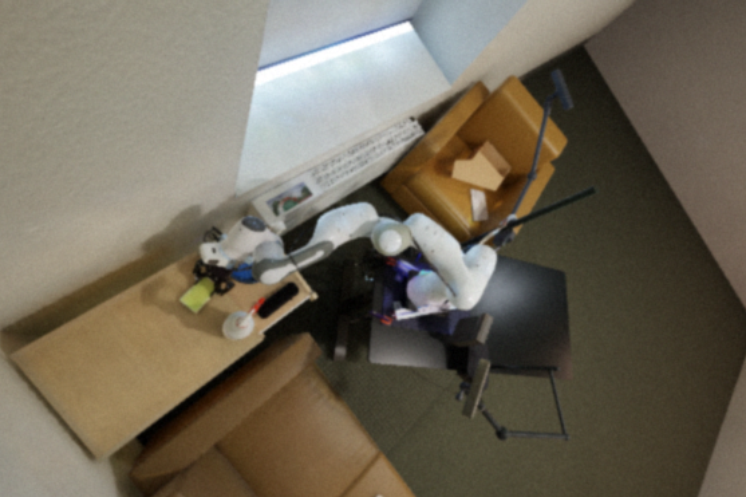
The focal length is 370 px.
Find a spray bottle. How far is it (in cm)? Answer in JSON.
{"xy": [232, 331], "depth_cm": 112.1}
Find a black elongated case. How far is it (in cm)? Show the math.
Position in the image: (265, 306)
Opposite edges: (258, 315), (297, 285)
Size in the image = sqrt((297 - 258)^2 + (315 - 285)^2) = 49 px
Actual size ≈ 18.1 cm
Distance from the camera = focal length * actual size / size in the image = 370 * 18.1 / 49 = 136.7 cm
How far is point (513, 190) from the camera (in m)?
2.343
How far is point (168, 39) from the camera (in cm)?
55.7
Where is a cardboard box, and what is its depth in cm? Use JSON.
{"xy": [473, 170], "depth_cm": 220.8}
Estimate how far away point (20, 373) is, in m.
1.049
